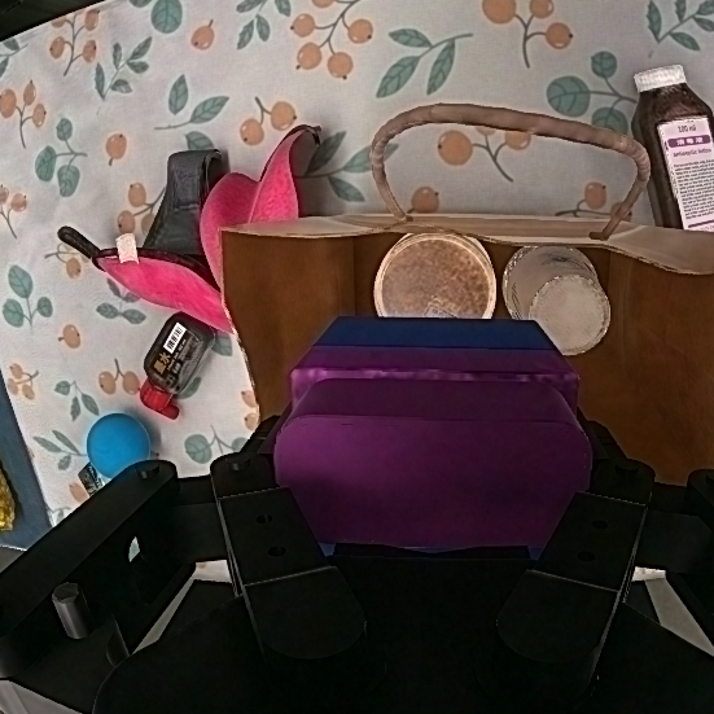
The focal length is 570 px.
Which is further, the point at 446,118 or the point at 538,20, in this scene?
the point at 538,20

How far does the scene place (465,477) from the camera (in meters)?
0.099

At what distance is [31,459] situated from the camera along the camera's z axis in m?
0.594

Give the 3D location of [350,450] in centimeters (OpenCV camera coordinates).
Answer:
(-0.1, 1.7, 10.0)

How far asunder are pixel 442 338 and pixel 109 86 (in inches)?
17.76

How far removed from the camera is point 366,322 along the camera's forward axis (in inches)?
6.47

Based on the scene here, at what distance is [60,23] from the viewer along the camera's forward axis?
16.96 inches

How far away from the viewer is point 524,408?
0.100 meters

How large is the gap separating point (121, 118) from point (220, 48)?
110 millimetres

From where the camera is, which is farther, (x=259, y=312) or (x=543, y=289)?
(x=543, y=289)

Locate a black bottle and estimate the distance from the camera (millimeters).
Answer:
(179, 349), 474 millimeters

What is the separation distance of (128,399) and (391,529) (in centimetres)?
49.2

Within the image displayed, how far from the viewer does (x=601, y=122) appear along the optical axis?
1.256 feet

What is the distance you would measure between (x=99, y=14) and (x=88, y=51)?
3.5cm

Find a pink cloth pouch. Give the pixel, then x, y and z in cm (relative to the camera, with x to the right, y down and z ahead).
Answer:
[188, 206], at (-13.3, -11.6, 42.2)

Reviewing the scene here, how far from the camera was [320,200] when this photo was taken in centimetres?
44.3

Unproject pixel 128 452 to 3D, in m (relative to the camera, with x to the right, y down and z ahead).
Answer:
(-0.212, 0.087, 0.494)

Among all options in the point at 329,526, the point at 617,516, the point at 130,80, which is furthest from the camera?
the point at 130,80

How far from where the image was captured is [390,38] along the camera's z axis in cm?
39.3
